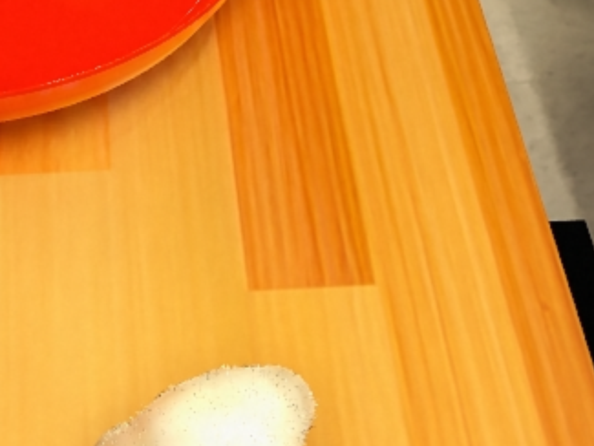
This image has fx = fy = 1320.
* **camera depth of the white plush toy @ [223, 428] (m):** 0.238
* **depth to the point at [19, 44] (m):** 0.350
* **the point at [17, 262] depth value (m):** 0.310
